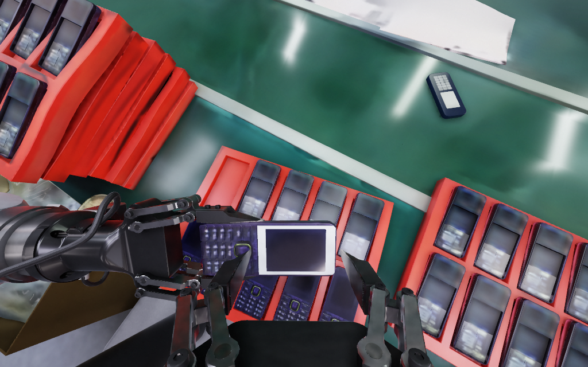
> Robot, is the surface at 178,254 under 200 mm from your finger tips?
yes
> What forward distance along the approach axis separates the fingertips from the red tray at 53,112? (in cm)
around 13.8 cm
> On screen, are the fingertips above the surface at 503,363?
yes
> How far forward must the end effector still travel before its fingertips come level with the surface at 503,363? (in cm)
around 9.0 cm
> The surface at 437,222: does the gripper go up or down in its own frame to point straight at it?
down
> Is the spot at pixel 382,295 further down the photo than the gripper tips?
yes
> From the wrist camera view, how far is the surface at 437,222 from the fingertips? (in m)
around 0.326 m
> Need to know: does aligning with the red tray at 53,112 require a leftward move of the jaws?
yes
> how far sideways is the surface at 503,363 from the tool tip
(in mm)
right: 320 mm
